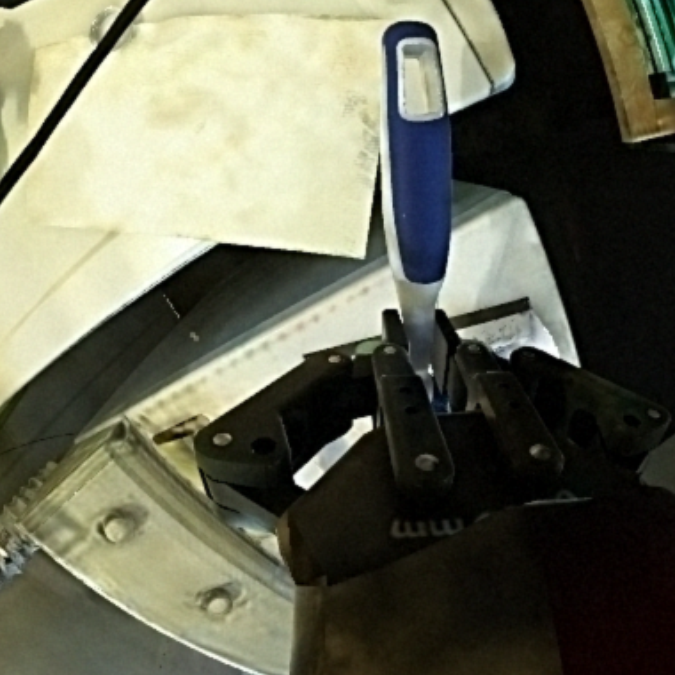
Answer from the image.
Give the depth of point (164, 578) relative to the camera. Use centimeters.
I'd estimate 40.7 centimeters.
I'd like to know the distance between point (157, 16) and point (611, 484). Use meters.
That's roughly 0.326 meters.
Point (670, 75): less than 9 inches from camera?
no
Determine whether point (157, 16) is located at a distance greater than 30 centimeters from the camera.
no
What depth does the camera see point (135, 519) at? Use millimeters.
Looks like 393 millimeters.
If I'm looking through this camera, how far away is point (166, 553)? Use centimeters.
Somewhere near 41.2 centimeters.
